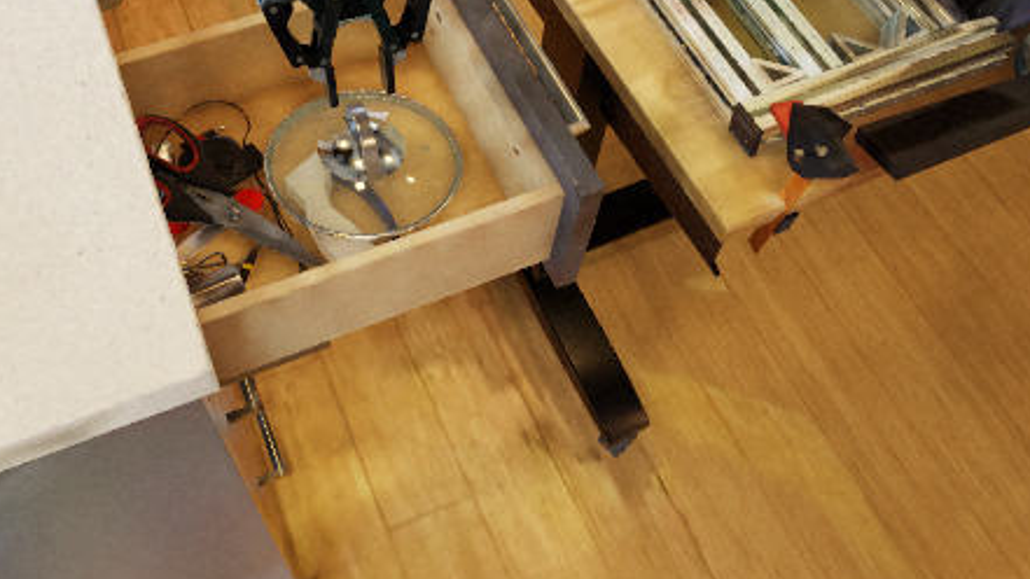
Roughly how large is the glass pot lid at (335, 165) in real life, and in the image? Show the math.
Real size ≈ 17.1 cm
Edges: (264, 165), (461, 165)
Size in the image = 461 − 264 = 197 px
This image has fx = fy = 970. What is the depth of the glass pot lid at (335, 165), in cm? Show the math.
Distance from the camera = focal length × real size / size in the image = 970 × 17.1 / 197 = 84.2 cm
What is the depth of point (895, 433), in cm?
151.8
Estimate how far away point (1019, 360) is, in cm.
158.2
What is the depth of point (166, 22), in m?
1.972
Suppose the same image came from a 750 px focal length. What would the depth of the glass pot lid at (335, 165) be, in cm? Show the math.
Distance from the camera = focal length × real size / size in the image = 750 × 17.1 / 197 = 65.1 cm
